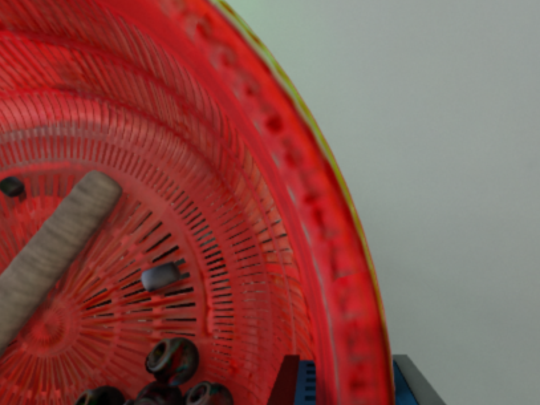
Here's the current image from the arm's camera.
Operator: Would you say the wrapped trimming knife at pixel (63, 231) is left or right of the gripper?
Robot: left
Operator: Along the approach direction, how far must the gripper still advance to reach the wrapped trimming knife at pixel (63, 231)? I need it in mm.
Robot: ~49mm
